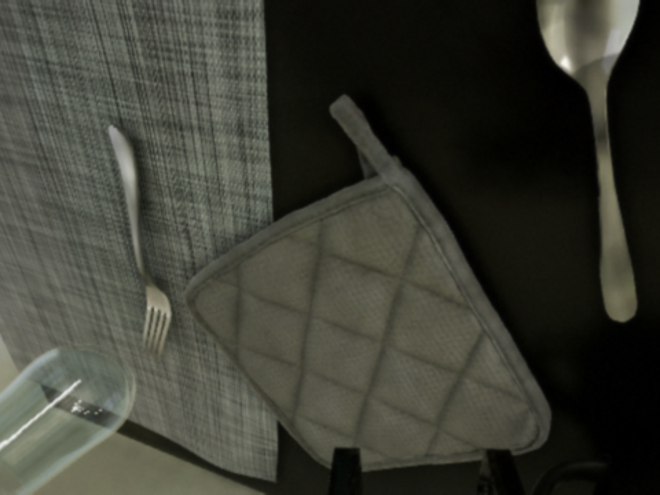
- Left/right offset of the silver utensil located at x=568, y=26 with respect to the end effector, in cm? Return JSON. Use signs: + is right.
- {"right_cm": 6.2}
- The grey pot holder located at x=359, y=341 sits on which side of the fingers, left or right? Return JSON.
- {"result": "left"}
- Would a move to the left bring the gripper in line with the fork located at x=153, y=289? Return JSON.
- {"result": true}
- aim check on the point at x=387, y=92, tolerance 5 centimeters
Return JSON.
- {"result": false}
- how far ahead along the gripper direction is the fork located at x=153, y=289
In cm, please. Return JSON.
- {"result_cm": 18.8}
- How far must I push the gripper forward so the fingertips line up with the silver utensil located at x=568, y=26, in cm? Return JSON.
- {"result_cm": 10.8}
